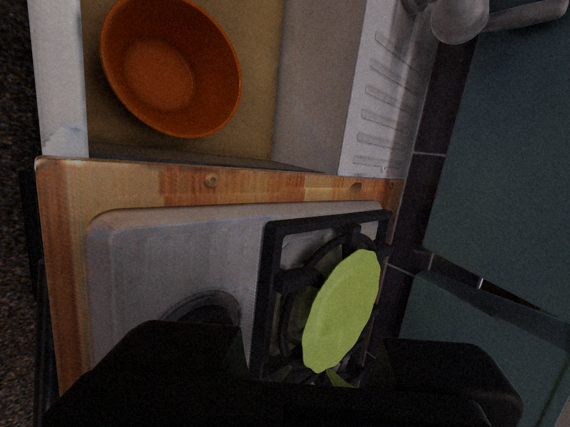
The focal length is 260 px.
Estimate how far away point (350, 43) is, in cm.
18.6
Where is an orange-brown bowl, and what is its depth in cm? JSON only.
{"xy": [153, 75], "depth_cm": 17.4}
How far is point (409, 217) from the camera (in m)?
0.282
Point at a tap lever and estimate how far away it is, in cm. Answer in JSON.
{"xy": [461, 15], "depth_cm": 16.9}
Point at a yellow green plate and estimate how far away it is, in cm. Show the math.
Location: (353, 288)
Edges: (309, 367), (373, 251)
Apparent span = √((373 − 309)² + (367 − 251)²) = 132 px
Actual span ≈ 9.3 cm
Depth = focal length × actual span / apparent span = 260 × 9.3 / 132 = 18.3 cm
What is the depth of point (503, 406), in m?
0.039
